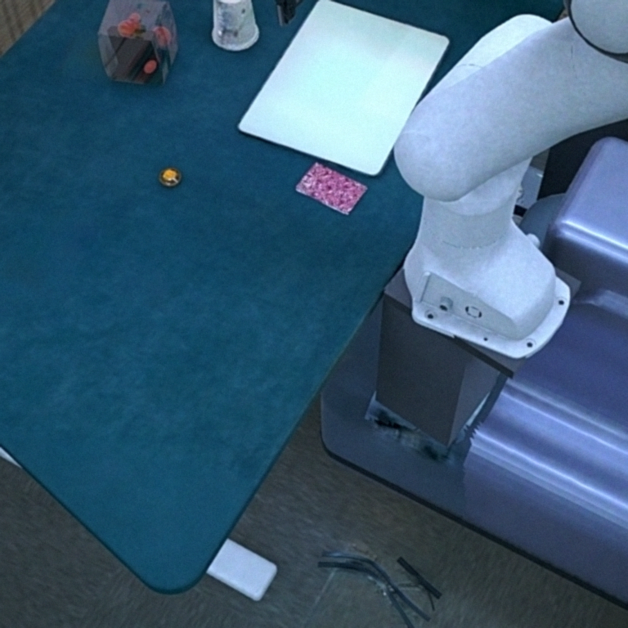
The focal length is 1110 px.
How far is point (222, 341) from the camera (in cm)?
147.0
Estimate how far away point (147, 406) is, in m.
1.42
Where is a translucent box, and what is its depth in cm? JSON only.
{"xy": [127, 55], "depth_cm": 165.6}
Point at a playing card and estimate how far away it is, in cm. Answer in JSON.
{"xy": [321, 186], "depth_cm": 159.7}
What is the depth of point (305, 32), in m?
1.75
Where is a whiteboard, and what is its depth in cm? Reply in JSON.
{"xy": [388, 63], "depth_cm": 171.7}
